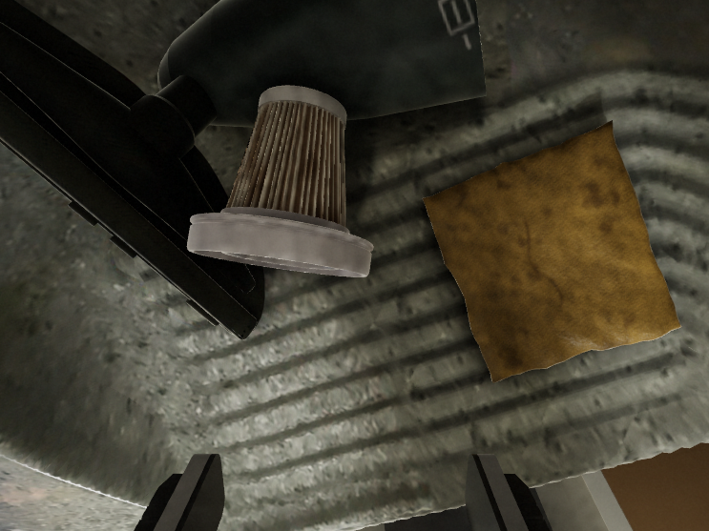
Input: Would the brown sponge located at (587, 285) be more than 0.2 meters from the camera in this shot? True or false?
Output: True
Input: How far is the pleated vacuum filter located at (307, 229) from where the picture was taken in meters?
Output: 0.20
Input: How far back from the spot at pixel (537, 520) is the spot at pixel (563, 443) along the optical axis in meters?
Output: 0.18
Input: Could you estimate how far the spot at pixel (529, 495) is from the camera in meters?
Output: 0.11
